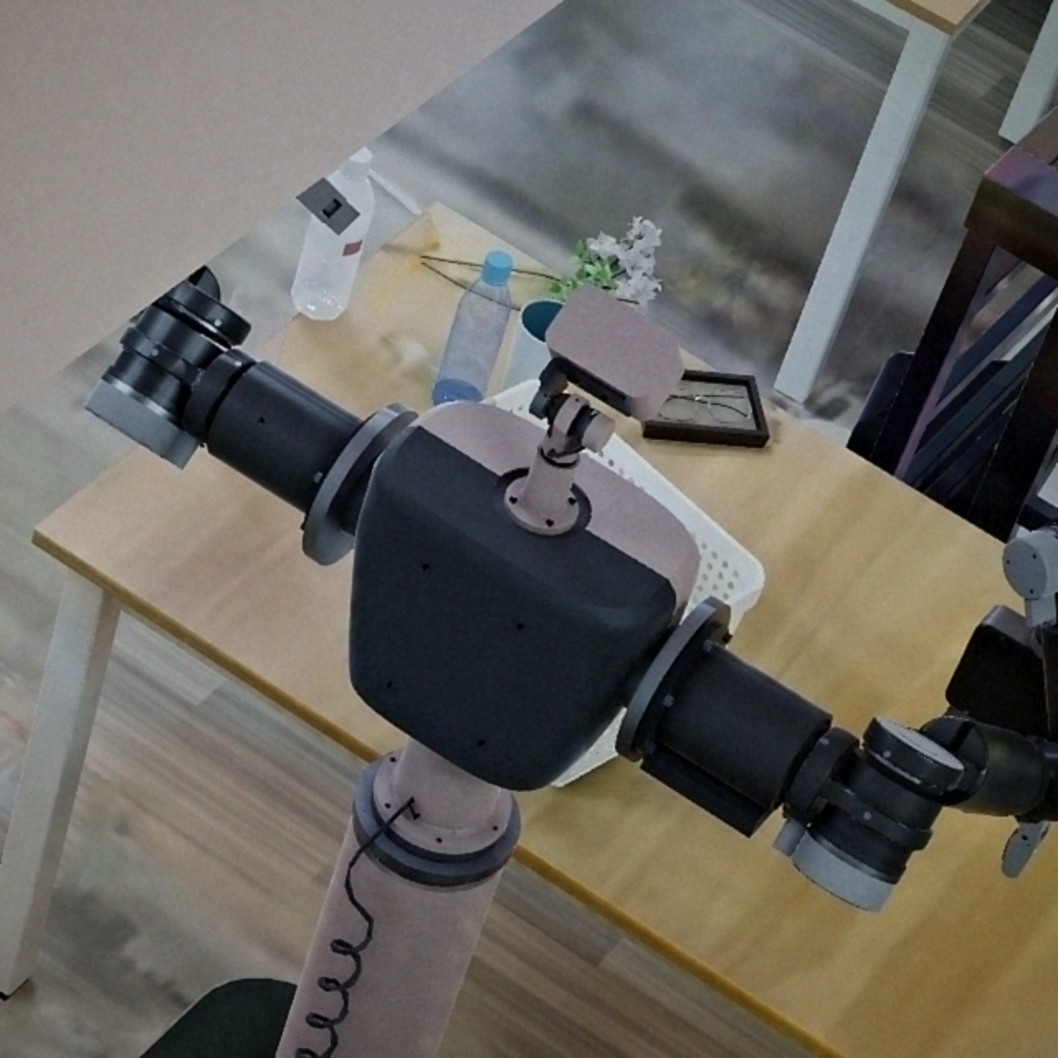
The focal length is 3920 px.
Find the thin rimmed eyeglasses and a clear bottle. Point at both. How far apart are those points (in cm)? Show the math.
Thin rimmed eyeglasses: at (681, 397), depth ≈ 449.3 cm
Clear bottle: at (460, 351), depth ≈ 433.9 cm
Offset across the image ≈ 25.5 cm
Depth offset = 449.3 - 433.9 = 15.4 cm
Total distance = sqrt(offset across the image^2 + depth offset^2) = sqrt(25.5^2 + 15.4^2) = 29.8 cm
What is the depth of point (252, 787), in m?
4.95
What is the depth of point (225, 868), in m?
4.85
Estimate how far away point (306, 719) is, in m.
4.05
